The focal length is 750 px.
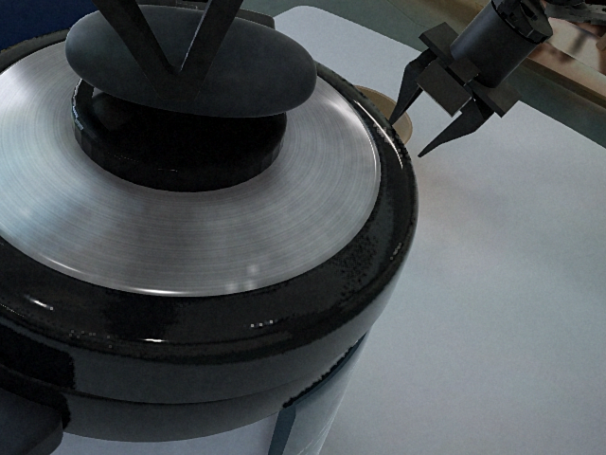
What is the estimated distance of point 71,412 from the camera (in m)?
0.315

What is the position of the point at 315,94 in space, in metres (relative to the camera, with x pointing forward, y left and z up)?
(0.406, -0.007, 0.072)

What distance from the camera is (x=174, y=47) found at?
0.314 meters

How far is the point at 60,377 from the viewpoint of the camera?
0.303 m

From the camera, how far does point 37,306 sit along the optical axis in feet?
0.943

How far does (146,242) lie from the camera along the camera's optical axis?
0.308 meters

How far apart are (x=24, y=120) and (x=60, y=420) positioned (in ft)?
0.453

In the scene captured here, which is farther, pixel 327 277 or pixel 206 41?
pixel 327 277

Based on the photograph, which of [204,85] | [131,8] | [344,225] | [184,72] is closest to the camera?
[131,8]

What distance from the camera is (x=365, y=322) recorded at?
34.1 cm

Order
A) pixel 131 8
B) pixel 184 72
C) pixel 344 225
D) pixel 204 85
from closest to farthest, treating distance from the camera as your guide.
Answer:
pixel 131 8, pixel 184 72, pixel 204 85, pixel 344 225

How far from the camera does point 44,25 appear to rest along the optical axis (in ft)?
3.406

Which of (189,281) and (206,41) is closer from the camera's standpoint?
(206,41)

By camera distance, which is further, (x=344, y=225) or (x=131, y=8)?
(x=344, y=225)

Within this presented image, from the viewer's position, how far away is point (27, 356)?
0.301 metres

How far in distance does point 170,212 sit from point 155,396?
7.7 centimetres

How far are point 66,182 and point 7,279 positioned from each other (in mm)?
51

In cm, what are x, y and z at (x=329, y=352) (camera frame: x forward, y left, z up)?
(33.0, -1.2, -5.5)

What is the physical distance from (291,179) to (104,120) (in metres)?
0.088

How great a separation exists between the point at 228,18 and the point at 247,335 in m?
0.121

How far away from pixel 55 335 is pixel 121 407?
0.046 metres

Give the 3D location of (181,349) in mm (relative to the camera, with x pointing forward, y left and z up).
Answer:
(289, 47, -47)

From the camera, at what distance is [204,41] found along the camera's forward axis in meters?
0.276
